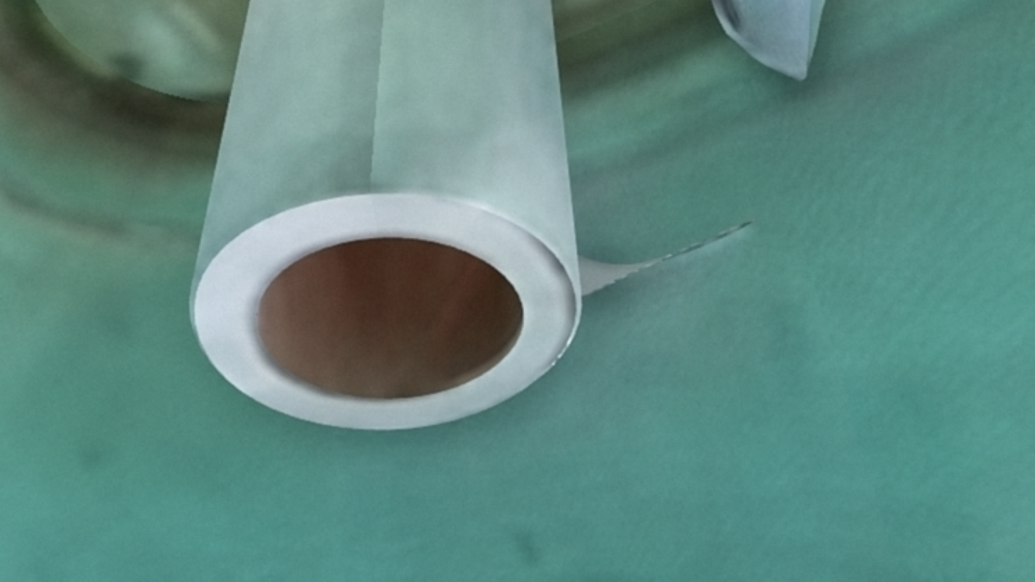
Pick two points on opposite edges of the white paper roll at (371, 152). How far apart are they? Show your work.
Actual size ≈ 9.8 cm
Endpoints: (249, 1), (547, 370)
Apparent size = √((547 - 249)² + (370 - 1)²) = 474 px
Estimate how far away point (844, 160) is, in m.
0.253
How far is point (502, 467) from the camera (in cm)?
24.3
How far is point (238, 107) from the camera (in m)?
0.204
